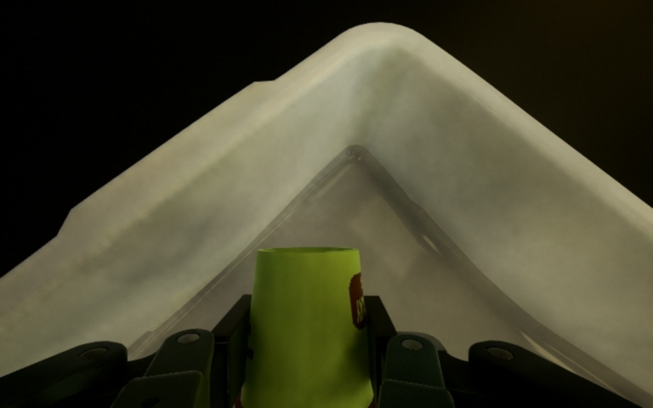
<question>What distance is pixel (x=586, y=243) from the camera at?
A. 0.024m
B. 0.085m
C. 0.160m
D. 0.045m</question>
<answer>C. 0.160m</answer>
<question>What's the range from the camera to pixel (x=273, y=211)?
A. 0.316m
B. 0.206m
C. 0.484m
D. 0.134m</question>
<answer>B. 0.206m</answer>
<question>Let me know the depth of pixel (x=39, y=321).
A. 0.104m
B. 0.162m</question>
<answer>A. 0.104m</answer>
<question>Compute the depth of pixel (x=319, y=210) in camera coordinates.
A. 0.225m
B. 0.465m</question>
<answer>A. 0.225m</answer>
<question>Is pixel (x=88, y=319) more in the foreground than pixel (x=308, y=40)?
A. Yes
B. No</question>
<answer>A. Yes</answer>
